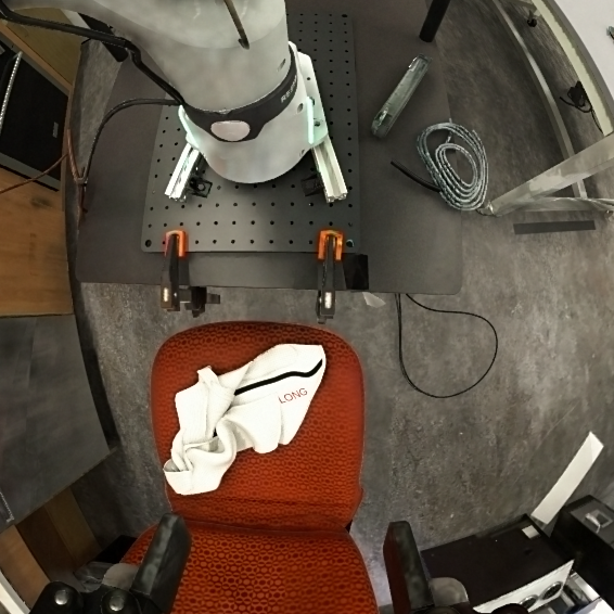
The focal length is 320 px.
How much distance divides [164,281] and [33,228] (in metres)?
1.043

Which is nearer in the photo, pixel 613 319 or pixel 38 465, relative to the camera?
pixel 38 465

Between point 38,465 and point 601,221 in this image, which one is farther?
point 601,221

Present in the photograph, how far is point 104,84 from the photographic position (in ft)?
3.840

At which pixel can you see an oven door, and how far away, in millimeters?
[38, 104], 819 millimeters

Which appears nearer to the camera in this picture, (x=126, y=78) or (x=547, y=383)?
(x=126, y=78)

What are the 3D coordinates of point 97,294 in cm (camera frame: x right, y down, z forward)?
(-91.5, -4.7, 118.4)

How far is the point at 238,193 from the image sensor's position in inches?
15.85

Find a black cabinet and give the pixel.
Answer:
(587, 523)

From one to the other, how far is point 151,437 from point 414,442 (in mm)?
1106

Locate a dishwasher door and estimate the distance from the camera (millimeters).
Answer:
(20, 394), 696 millimeters

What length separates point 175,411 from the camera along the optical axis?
0.667 m

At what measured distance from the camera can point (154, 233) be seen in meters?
0.405

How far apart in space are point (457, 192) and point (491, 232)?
94.3cm

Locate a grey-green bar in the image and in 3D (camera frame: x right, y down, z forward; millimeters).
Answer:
(393, 107), at (119, -274, 370)

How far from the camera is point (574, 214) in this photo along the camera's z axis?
1.134m

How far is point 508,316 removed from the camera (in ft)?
3.777

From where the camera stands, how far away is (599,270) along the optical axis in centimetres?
113.5

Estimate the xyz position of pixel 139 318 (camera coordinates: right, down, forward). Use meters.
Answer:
(-0.684, 0.051, 1.181)

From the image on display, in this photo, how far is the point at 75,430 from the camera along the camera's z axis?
91.4cm

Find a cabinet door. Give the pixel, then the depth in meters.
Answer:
[14,260], 0.777 meters

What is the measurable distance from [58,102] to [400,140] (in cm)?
158.2

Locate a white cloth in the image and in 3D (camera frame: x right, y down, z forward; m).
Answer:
[250, 417], at (-0.121, 0.235, 0.648)
